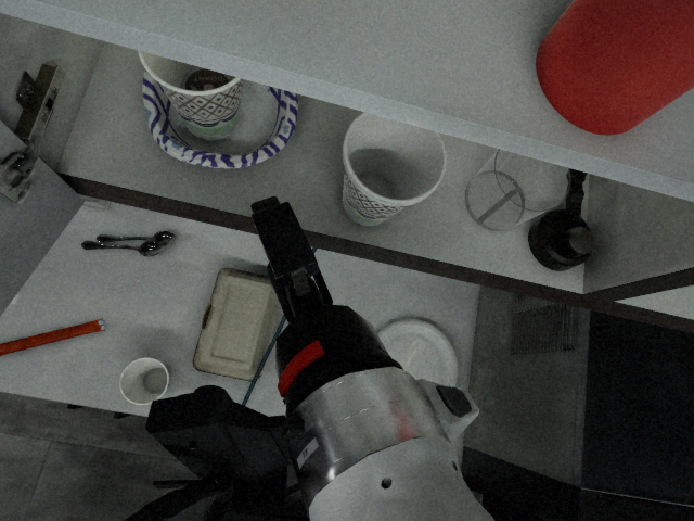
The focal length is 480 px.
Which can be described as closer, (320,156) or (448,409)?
(448,409)

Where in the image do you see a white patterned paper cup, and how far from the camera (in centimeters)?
[373,206], 42.6 centimeters

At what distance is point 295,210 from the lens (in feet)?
1.646

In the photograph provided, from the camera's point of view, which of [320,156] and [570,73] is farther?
[320,156]

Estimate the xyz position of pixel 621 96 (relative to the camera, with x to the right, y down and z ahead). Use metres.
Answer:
(0.144, -0.086, 0.244)

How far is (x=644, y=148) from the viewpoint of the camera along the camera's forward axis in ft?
0.923

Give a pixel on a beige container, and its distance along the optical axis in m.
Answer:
(231, 344), 1.026 m

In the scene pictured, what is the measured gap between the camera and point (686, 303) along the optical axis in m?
0.553

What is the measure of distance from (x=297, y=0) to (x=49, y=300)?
1.028 meters

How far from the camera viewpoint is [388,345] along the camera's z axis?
1.152 meters

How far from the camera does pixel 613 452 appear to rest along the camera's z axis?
717 millimetres

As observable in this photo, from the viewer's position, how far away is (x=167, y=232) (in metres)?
1.120

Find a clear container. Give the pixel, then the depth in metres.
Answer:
[493, 195], 0.469 metres

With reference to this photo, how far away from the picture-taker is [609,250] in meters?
0.503

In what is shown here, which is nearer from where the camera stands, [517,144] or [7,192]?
[517,144]

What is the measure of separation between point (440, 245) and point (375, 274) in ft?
2.213

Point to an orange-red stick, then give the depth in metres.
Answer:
[41, 340], 1.028 metres

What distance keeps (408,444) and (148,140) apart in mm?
406

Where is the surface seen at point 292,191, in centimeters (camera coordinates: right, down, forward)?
(-5.7, -7.3, 50.6)

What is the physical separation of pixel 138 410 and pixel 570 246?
0.930 metres

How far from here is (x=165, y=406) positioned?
253 mm
